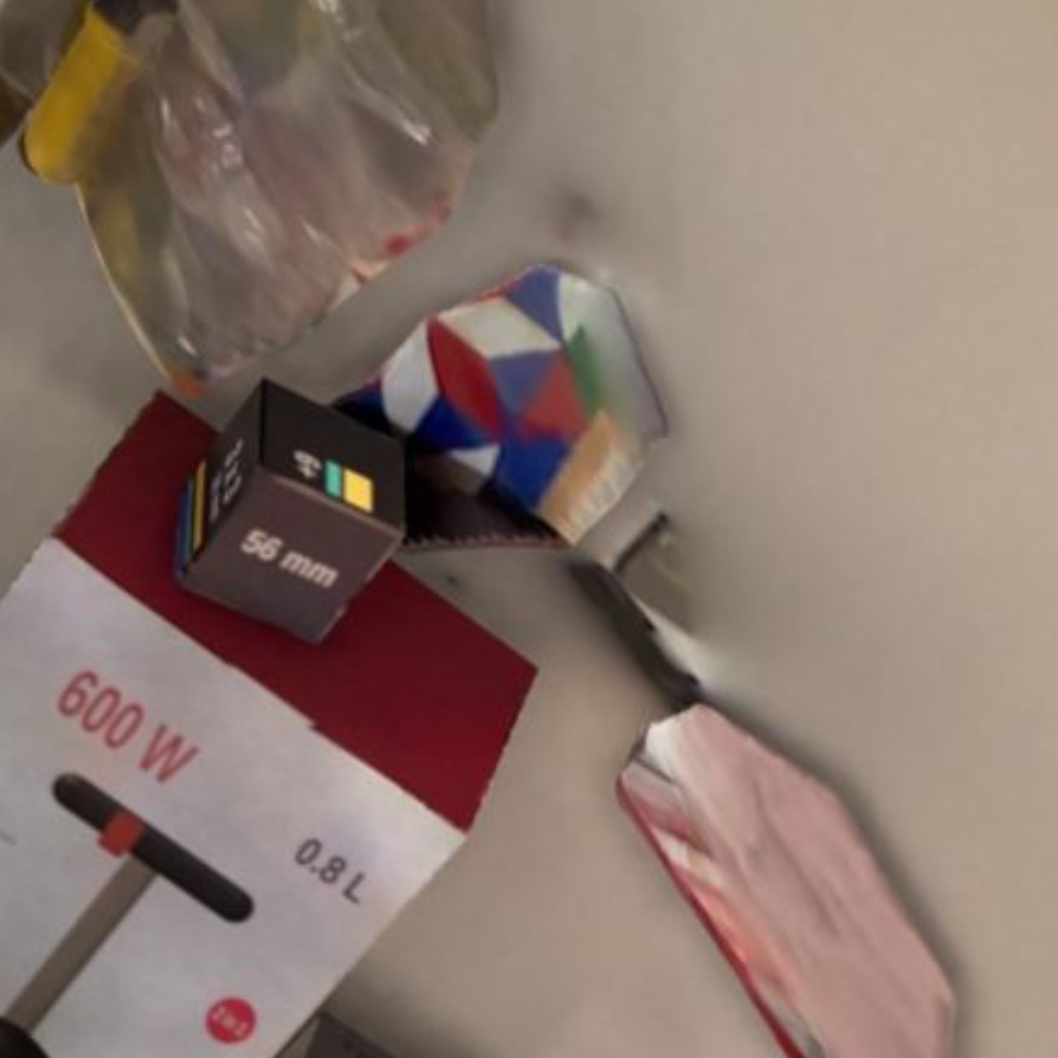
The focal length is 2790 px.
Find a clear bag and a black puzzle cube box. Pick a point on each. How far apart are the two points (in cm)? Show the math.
Clear bag: at (262, 105), depth: about 101.3 cm
Black puzzle cube box: at (306, 475), depth: about 101.5 cm
Offset in the image plane: about 13.5 cm
Depth offset = 101.5 - 101.3 = 0.2 cm
Straight-line distance = sqrt(offset in the image plane^2 + depth offset^2) = sqrt(13.5^2 + 0.2^2) = 13.5 cm
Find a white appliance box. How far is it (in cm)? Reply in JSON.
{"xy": [202, 841], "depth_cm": 106.8}
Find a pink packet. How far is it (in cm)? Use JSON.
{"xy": [785, 841], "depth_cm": 115.2}
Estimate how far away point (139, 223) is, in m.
1.050
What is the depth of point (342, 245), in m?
1.037
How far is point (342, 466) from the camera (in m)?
1.033
